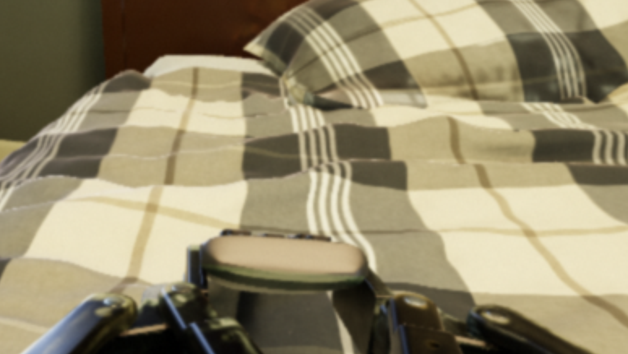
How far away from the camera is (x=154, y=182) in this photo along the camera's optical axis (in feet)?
1.41

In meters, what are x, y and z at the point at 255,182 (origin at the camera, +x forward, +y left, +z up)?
(0.403, 0.054, -0.005)

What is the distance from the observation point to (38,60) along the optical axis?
5.073ft

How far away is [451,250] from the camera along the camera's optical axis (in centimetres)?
39.7

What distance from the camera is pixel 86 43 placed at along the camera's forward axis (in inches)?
60.58

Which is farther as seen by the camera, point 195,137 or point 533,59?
point 533,59

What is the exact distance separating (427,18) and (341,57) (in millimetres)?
142

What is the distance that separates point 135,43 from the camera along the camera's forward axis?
1.14m

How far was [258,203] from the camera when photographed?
39.5cm

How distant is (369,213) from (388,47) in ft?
1.32

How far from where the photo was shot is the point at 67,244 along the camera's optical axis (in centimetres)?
29.6

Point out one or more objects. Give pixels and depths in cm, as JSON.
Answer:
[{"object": "plaid pillow", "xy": [365, 57], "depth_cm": 75.8}]

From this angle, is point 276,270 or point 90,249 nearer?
point 276,270

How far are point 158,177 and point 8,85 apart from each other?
5.112ft

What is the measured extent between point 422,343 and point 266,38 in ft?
3.05

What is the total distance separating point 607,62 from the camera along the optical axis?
0.80 m

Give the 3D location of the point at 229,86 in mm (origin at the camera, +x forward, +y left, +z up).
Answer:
(739, 140, 142)

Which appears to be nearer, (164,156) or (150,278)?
(150,278)
